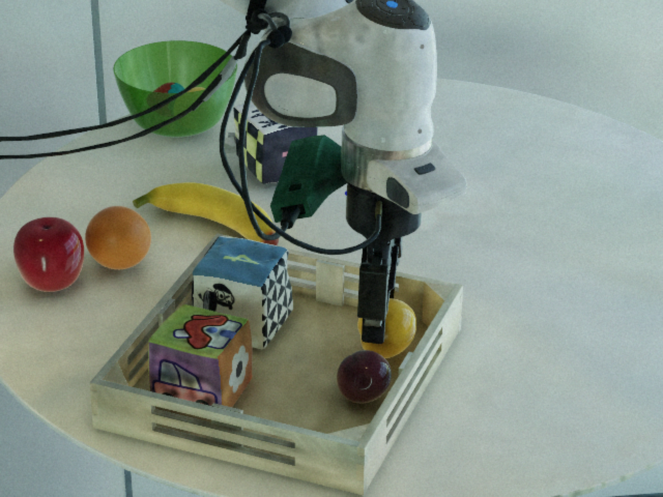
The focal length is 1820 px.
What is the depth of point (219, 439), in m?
1.729
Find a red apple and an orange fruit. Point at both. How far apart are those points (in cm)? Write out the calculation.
Red apple: pixel (38, 246), depth ≈ 193.5 cm
Orange fruit: pixel (115, 245), depth ≈ 197.4 cm
Offset across the image ≈ 7.7 cm
Depth offset = 197.4 - 193.5 = 3.9 cm
Straight-line distance = sqrt(offset across the image^2 + depth offset^2) = sqrt(7.7^2 + 3.9^2) = 8.6 cm
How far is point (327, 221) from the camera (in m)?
2.113
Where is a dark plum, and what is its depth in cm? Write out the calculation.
Pixel: (370, 381)
Edges: (336, 376), (391, 376)
Apparent size = 391 - 336 = 55 px
Actual size ≈ 5.3 cm
Depth = focal length * actual size / apparent size = 1820 * 5.3 / 55 = 175.4 cm
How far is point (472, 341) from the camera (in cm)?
190.5
